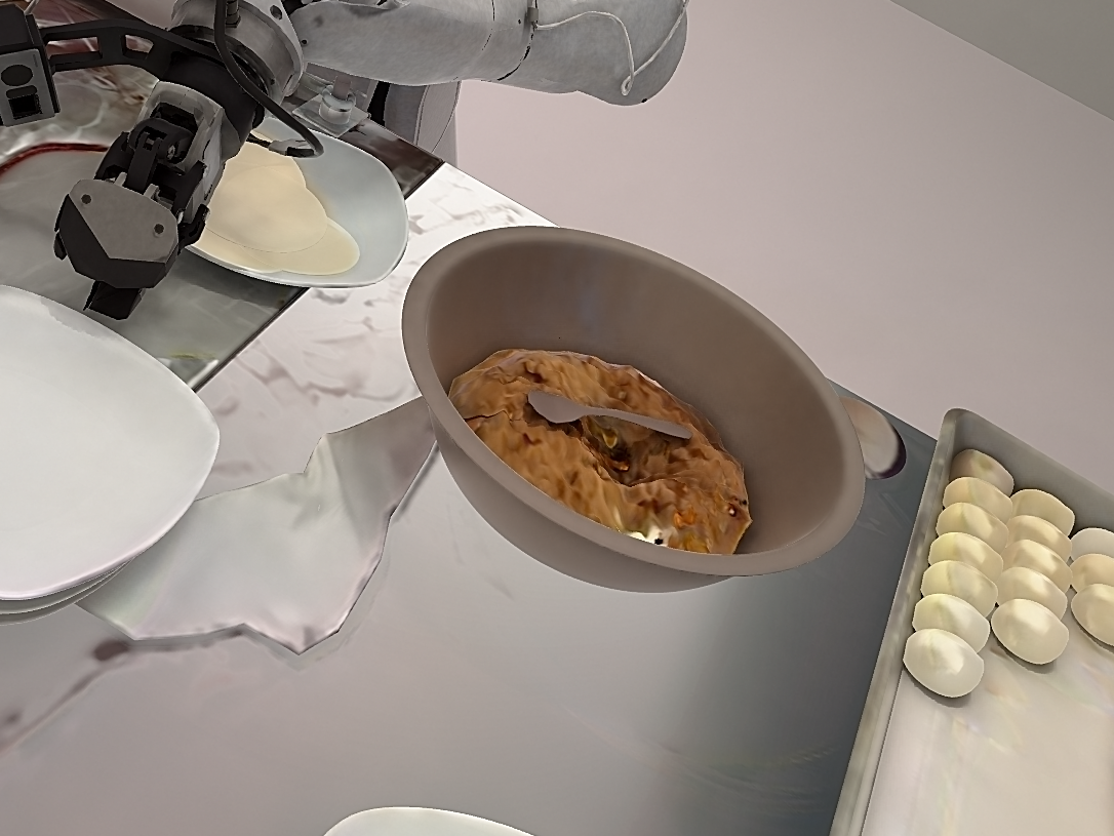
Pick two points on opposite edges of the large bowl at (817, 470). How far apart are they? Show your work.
True span ≈ 27.7 cm
Edges: (402, 308), (848, 531)
Apparent span = √((848 - 402)² + (531 - 308)²) = 499 px
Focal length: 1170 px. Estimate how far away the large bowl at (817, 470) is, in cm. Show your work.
Depth = focal length · true span / apparent span = 1170 · 27.7 / 499 = 64.9 cm
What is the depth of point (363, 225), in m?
0.825
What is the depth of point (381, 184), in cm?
85.3
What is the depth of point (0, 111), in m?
0.659
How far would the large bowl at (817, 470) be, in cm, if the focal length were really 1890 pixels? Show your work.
Depth = focal length · true span / apparent span = 1890 · 27.7 / 499 = 104.9 cm
